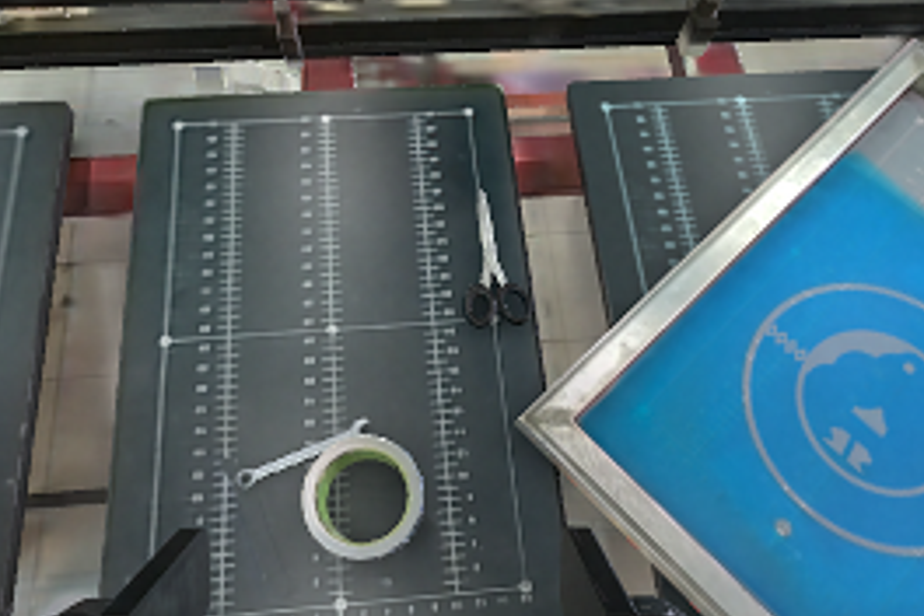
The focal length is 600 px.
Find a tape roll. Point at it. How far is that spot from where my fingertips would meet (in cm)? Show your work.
Where the fingertips would meet: at (390, 540), depth ≈ 16.0 cm
Tape roll: at (320, 530), depth ≈ 48.0 cm
Forward = object depth − fingertip depth = 48.0 − 16.0 = 32.0 cm
Right of the fingertips ≈ -8.8 cm
Down from the fingertips ≈ 9.3 cm
Total distance = √(forward² + right² + down²) = √(32.0² + (-8.8)² + 9.3²) = 34.5 cm
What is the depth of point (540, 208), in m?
1.589
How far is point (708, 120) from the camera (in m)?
0.684
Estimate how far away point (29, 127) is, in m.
0.645
